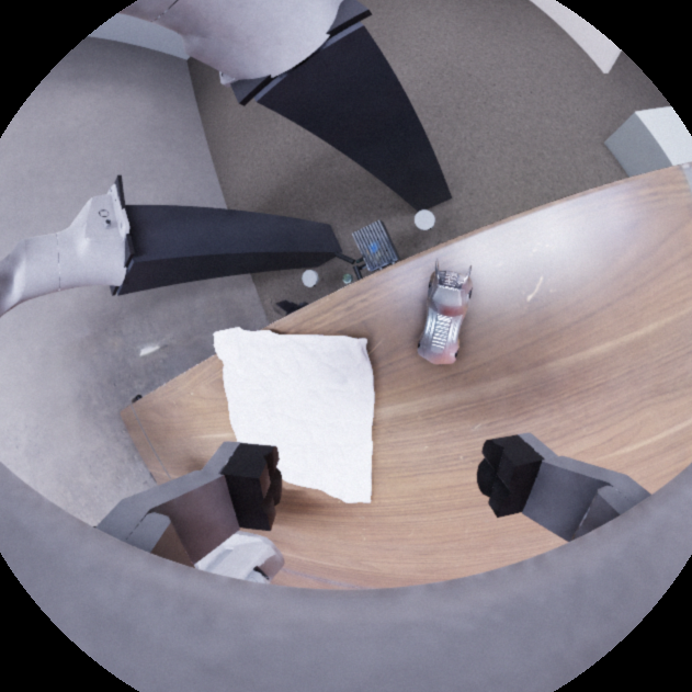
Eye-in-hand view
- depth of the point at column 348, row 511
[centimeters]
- 30.5 cm or so.
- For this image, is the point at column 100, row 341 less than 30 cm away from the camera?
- Nope
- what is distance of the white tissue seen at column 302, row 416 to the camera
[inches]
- 10.9 in from the camera.
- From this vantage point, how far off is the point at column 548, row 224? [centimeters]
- Roughly 14.2 cm from the viewpoint.
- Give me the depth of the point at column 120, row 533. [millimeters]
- The depth is 28 mm.
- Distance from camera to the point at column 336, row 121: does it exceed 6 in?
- Yep
